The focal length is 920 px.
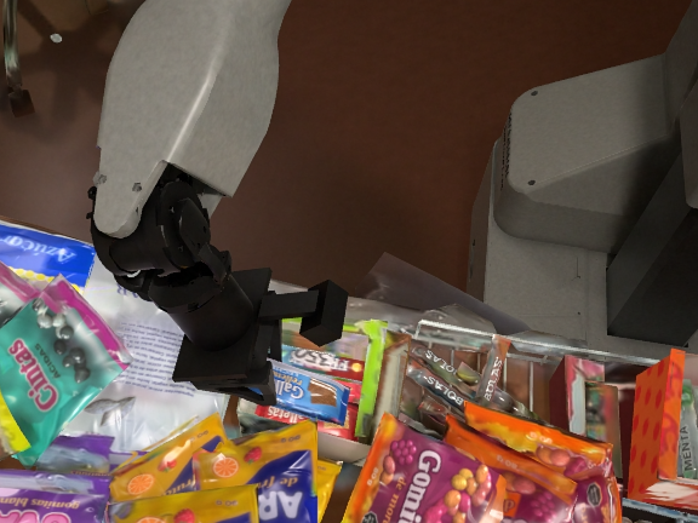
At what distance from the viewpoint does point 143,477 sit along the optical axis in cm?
73.4

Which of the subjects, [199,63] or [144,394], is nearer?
[199,63]

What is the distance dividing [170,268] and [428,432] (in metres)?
0.332

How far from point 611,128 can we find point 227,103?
88.4 cm

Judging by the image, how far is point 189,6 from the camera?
62.3 cm

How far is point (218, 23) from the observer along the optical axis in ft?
2.008

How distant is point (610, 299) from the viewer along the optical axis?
1.416 meters

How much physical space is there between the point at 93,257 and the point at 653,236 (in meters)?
0.762

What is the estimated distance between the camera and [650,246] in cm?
126.8

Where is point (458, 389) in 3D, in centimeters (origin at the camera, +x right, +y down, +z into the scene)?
(10.5, 12.2, 88.2)

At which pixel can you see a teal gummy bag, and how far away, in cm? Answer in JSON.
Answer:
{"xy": [41, 365], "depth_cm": 76.1}

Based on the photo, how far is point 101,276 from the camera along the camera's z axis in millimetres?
857

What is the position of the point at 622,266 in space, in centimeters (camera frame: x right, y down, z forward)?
(40.5, 0.8, 138.1)

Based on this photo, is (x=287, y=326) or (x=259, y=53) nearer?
(x=259, y=53)

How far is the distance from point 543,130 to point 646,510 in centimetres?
78.8

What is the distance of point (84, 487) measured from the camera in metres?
0.727

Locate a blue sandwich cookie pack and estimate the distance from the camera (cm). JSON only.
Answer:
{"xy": [295, 395], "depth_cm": 79.7}

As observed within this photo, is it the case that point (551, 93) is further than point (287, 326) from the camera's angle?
Yes

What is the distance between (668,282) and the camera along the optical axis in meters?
1.262
